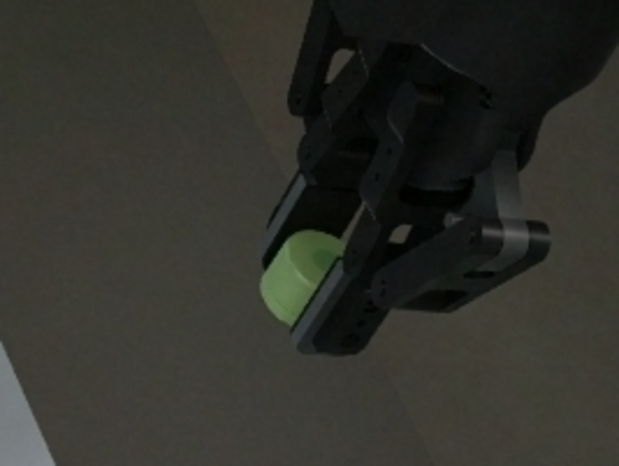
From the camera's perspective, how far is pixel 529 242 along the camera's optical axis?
0.975 metres

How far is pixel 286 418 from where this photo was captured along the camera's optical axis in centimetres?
272.1

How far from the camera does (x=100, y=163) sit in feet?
9.347

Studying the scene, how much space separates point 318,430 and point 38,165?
32.4cm

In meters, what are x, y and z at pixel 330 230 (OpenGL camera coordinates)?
(0.007, 0.001, -1.069)

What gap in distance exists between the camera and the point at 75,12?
298.4 cm

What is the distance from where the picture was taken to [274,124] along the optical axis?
299.8 centimetres

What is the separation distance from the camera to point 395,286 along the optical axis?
1.003 m

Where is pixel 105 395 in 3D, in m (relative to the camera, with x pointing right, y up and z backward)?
(-0.158, -0.126, -2.645)

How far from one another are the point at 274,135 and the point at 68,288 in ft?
1.113

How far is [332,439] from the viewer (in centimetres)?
272.8

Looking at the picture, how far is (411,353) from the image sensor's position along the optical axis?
2.852m

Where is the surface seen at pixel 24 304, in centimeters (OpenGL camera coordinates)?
(-22.3, -5.6, -267.9)

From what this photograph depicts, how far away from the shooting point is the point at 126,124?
114.28 inches

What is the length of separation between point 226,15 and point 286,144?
0.542 ft
